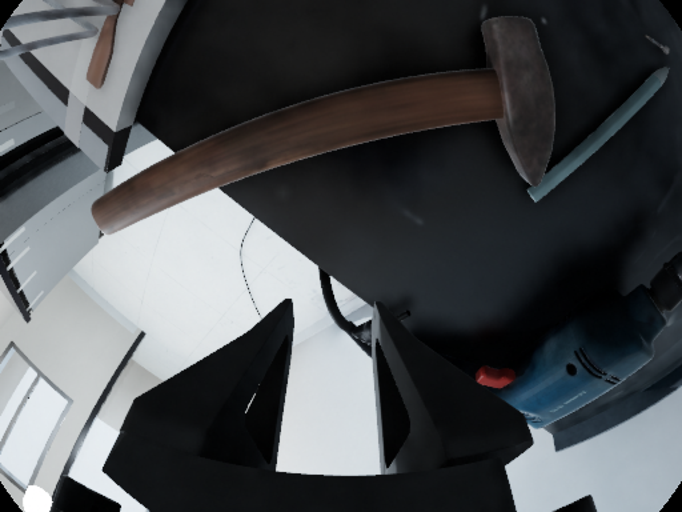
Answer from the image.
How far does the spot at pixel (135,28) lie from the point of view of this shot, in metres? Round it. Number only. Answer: 0.08
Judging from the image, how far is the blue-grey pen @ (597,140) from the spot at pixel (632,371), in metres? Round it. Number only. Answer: 0.16
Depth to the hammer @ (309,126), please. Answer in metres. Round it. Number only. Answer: 0.11
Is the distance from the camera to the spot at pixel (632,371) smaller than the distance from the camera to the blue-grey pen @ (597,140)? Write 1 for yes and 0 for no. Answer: 0
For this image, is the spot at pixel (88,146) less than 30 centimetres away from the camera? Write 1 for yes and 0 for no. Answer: 1
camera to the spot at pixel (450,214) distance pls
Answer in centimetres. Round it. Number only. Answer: 14
